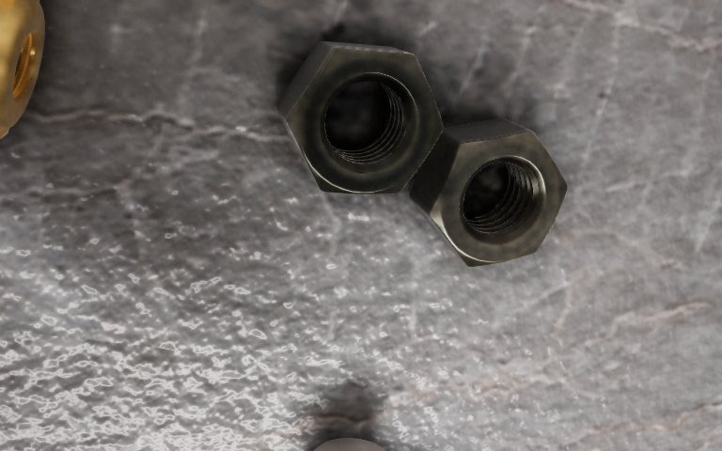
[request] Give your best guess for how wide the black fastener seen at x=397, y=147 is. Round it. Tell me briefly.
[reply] Roughly 0.02 meters.
